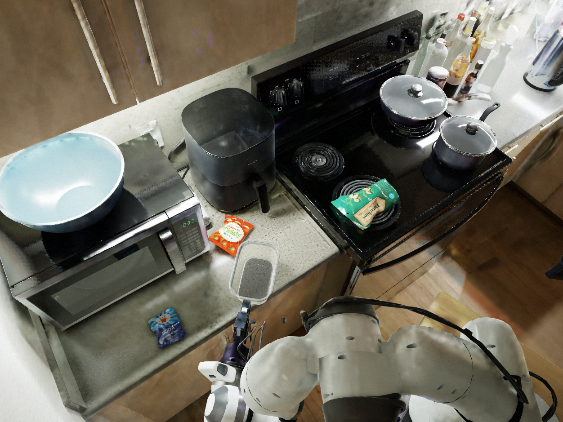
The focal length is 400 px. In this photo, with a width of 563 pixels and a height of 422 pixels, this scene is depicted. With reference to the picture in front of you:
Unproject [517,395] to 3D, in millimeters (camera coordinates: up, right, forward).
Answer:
(-307, 392, 660)

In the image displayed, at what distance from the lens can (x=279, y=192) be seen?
4.717 feet

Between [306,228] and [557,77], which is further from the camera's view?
[557,77]

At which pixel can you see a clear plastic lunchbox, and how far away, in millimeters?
(249, 258), 1279 millimeters

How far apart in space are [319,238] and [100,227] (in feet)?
2.222

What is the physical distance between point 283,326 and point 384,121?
961 mm

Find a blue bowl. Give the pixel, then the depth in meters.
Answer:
(45, 175), 1.040 meters

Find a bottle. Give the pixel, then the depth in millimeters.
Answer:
(459, 68), 1645 millimeters

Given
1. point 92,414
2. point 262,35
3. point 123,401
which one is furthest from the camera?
point 123,401

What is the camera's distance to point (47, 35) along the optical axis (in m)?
0.634

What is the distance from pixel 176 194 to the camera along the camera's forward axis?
42.26 inches

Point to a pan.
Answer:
[401,120]

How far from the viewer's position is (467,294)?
2.173m

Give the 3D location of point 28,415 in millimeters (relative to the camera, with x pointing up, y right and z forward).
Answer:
(-382, -472, 737)

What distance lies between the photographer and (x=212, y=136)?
118.0 cm

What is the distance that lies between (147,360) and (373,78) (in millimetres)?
1302

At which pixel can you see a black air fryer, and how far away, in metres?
(217, 158), 1.153 metres

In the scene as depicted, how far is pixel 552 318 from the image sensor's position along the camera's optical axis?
211.1 centimetres

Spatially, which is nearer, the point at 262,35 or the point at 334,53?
the point at 262,35

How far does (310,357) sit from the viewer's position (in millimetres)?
625

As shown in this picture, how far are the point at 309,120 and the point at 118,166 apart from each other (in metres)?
0.772

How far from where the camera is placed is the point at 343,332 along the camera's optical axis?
0.616m
